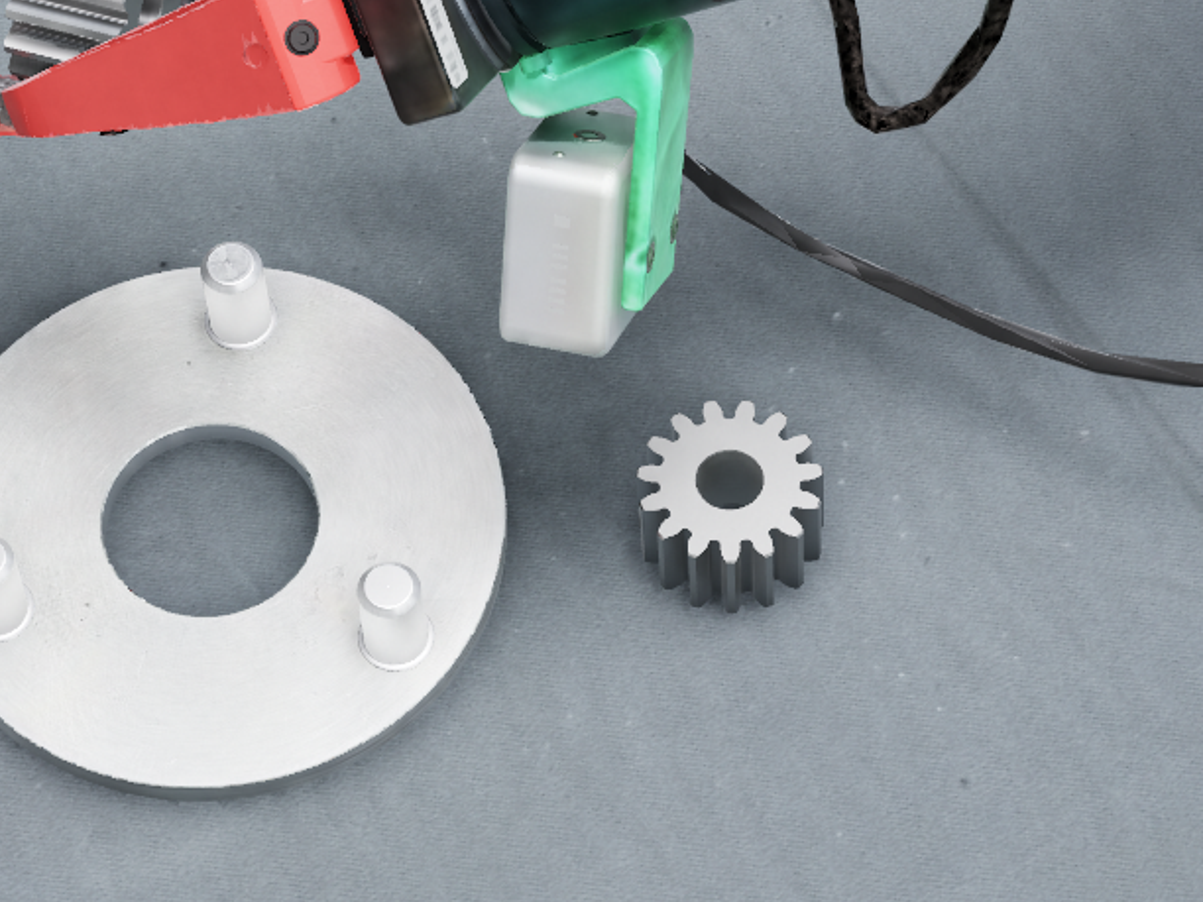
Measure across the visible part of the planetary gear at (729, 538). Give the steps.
Actual size ≈ 4.4 cm
Edge pixels: (729, 418), (729, 613)
Size in pixels = 613 - 418 = 195 px
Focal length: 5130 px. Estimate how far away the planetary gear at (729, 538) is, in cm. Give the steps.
Distance from the camera = focal length × actual size / size in pixels = 5130 × 4.4 / 195 = 115.8 cm
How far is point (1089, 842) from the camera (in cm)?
113.7
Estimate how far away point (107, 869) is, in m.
1.158
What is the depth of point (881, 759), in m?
1.152
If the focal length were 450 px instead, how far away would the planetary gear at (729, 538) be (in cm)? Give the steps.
Distance from the camera = focal length × actual size / size in pixels = 450 × 4.4 / 195 = 10.2 cm
